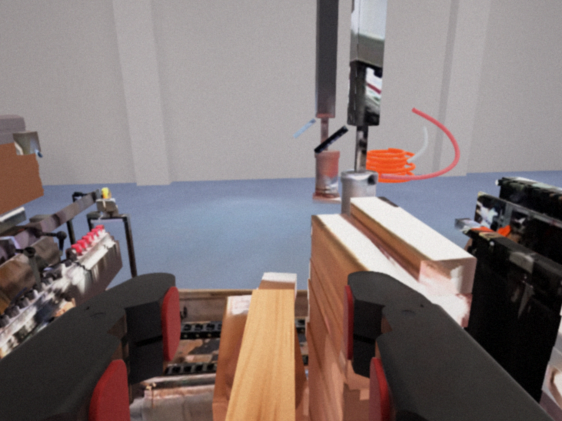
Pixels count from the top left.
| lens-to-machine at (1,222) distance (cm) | 90.8 |
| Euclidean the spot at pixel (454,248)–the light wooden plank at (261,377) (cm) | 17.5 |
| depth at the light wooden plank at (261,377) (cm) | 24.7 |
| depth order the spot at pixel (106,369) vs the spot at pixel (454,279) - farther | spot at pixel (454,279) |
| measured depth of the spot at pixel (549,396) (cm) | 55.4 |
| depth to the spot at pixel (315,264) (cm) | 40.5 |
